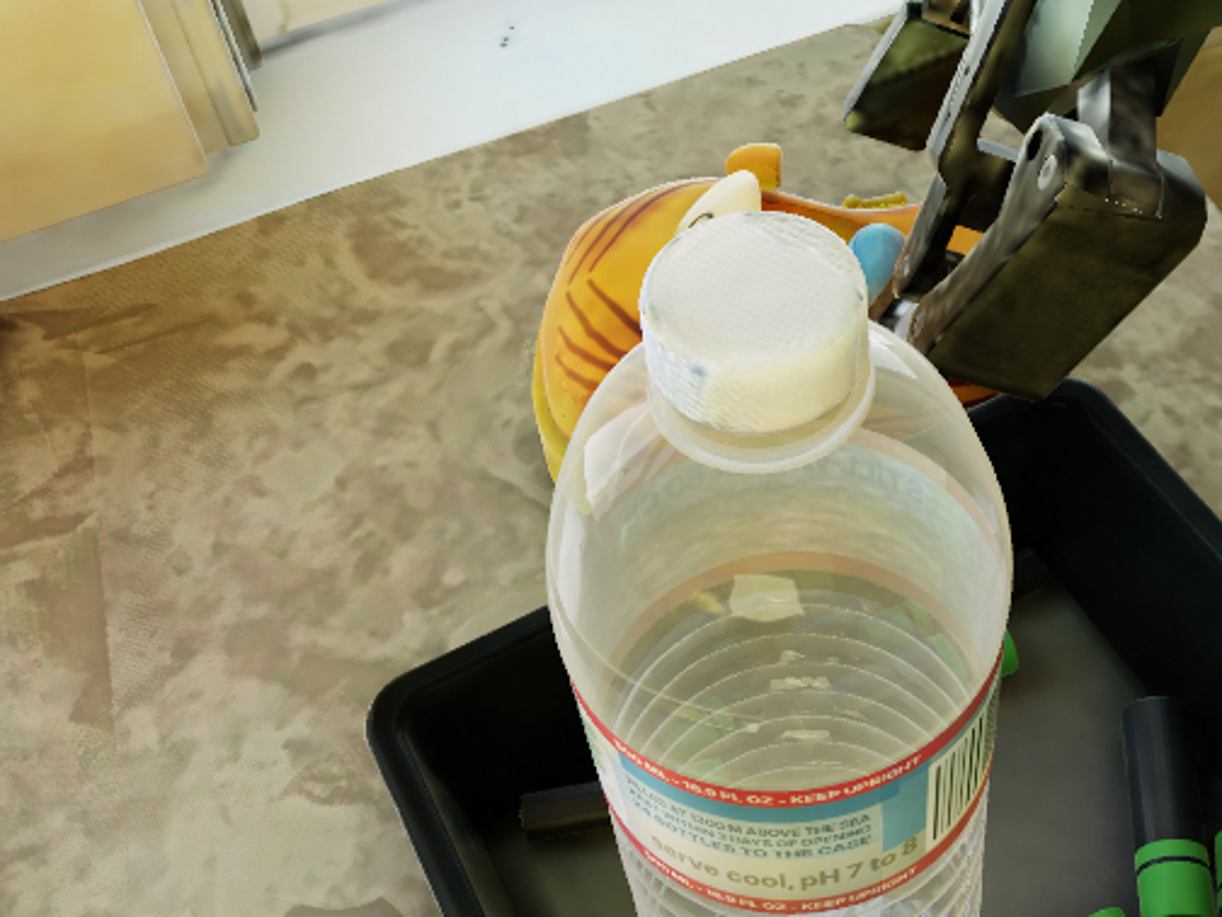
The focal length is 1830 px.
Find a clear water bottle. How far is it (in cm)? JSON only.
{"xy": [840, 564], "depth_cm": 21.9}
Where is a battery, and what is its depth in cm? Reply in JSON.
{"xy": [1165, 728], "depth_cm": 37.6}
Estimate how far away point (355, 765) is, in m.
0.412
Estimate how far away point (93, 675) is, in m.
0.432
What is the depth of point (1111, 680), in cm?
40.0
